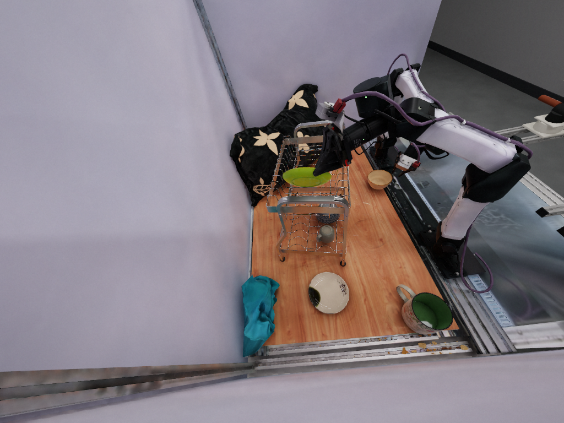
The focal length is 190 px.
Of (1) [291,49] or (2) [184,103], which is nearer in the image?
(2) [184,103]

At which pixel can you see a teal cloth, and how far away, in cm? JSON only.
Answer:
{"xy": [258, 331], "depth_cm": 65.7}

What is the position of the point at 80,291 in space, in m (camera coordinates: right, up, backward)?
(-0.268, -0.106, -0.257)

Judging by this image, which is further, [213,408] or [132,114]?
[132,114]

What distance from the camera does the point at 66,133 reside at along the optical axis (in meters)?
0.271

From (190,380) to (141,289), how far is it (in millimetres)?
203

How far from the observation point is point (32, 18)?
10.06 inches

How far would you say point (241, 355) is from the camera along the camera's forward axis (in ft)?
2.253

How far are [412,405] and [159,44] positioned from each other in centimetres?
80.6

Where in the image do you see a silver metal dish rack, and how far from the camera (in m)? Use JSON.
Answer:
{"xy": [294, 198], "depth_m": 0.528}

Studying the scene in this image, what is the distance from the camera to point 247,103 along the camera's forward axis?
1.143 meters

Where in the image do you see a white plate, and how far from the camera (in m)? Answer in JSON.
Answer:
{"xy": [324, 294], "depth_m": 0.748}

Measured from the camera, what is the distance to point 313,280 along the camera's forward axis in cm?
77.5

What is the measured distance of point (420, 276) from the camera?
28.56 inches

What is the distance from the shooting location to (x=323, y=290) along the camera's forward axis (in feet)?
2.484

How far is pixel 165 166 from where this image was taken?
0.464 m

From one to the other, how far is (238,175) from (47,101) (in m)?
0.770

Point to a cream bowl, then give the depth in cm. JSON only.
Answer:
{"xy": [379, 182], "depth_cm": 101.8}

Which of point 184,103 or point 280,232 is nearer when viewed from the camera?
point 184,103

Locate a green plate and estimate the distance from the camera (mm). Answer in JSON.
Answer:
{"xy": [294, 179], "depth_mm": 586}

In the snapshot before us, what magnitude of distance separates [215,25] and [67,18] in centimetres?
79.8

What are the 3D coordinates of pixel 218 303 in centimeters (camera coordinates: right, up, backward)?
(-19.5, -28.4, -59.8)
